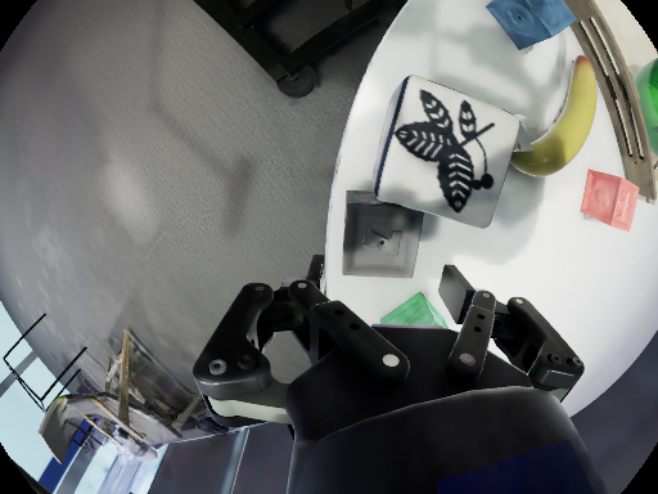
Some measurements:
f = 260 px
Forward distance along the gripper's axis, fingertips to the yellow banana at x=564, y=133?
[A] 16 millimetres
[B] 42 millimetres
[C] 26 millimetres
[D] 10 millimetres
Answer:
[B] 42 millimetres
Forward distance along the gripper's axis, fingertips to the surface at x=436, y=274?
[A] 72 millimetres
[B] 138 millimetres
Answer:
[A] 72 millimetres
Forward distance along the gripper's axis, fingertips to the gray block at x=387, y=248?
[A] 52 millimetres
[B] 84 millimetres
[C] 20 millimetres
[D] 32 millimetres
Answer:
[C] 20 millimetres
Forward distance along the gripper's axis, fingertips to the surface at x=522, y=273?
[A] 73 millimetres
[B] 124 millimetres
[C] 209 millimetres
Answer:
[A] 73 millimetres
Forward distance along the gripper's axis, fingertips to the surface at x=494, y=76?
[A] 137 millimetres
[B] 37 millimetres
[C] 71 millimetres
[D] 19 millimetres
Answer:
[C] 71 millimetres
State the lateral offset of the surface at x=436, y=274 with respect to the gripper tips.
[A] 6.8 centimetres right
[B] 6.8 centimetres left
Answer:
[A] 6.8 centimetres right
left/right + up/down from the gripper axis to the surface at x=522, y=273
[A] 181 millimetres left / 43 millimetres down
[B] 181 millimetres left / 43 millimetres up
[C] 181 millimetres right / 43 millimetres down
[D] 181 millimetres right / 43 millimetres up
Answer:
[C] 181 millimetres right / 43 millimetres down
